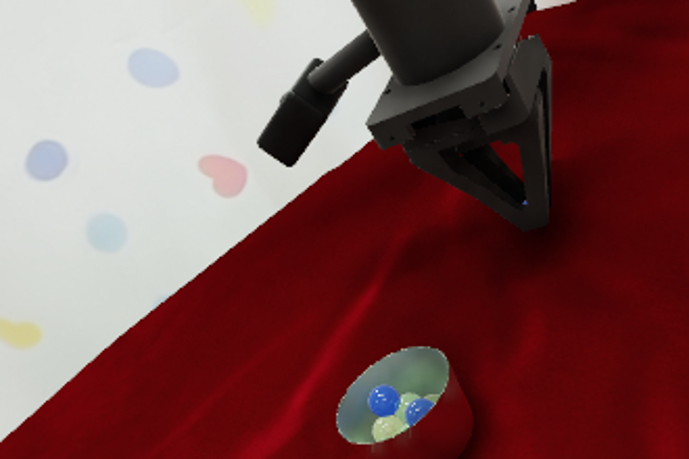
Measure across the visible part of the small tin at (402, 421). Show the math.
True span ≈ 4.8 cm
Edges: (366, 458), (453, 372)
Span in the image = √((453 − 366)² + (458 − 372)²) = 122 px
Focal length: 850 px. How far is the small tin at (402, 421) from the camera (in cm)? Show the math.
Depth = focal length × true span / span in the image = 850 × 4.8 / 122 = 33.4 cm
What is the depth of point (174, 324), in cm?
59.3
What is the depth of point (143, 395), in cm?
53.2
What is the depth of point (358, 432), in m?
0.36
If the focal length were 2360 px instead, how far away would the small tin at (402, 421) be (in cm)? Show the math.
Depth = focal length × true span / span in the image = 2360 × 4.8 / 122 = 92.9 cm
